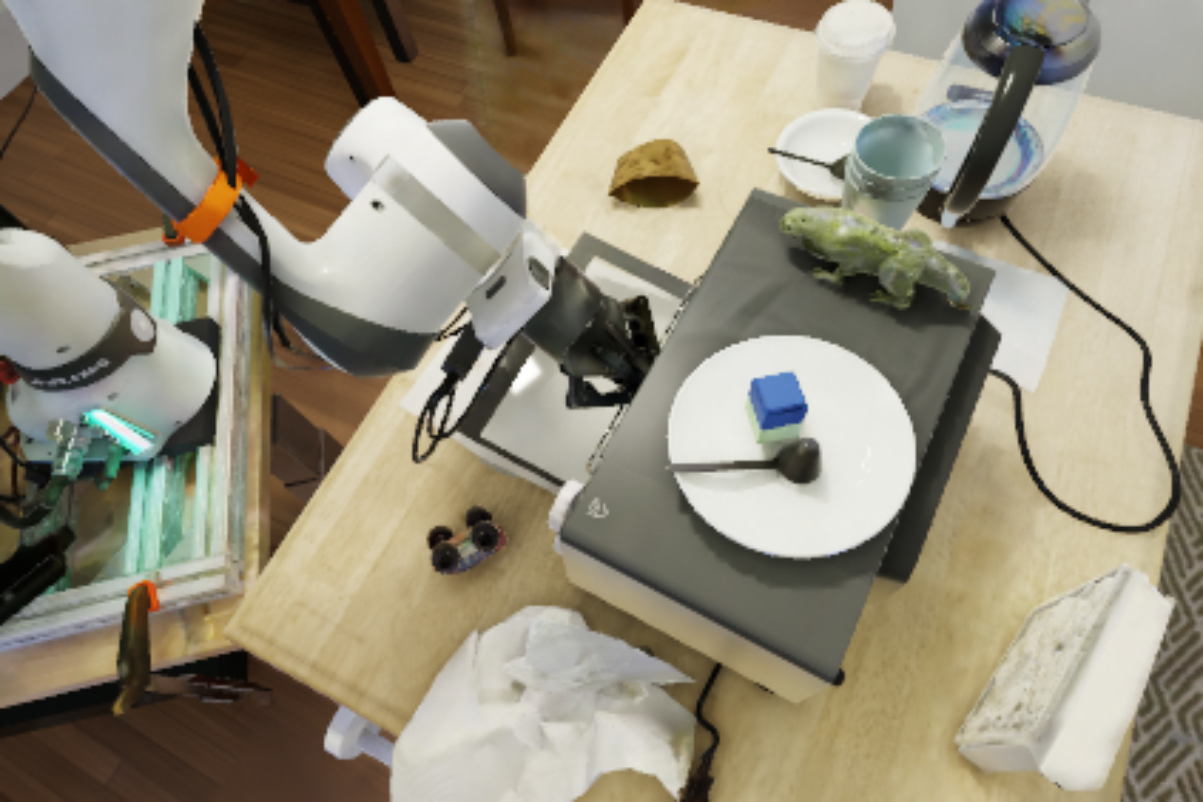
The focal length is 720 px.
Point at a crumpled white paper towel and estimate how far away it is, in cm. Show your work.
Location: (519, 712)
Opposite edges: (406, 727), (670, 699)
Size in pixels = √((670 − 406)² + (727 − 699)²) = 265 px
Actual size ≈ 23.1 cm
Depth = focal length × actual size ÷ size in pixels = 720 × 23.1 ÷ 265 = 62.8 cm
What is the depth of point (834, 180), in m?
0.89
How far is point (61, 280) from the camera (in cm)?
65.8
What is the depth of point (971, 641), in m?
0.66
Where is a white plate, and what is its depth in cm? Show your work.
Location: (837, 376)
Opposite edges: (669, 446), (915, 446)
Size in pixels = 915 − 669 = 246 px
Actual size ≈ 17.3 cm
Depth = focal length × actual size ÷ size in pixels = 720 × 17.3 ÷ 246 = 50.6 cm
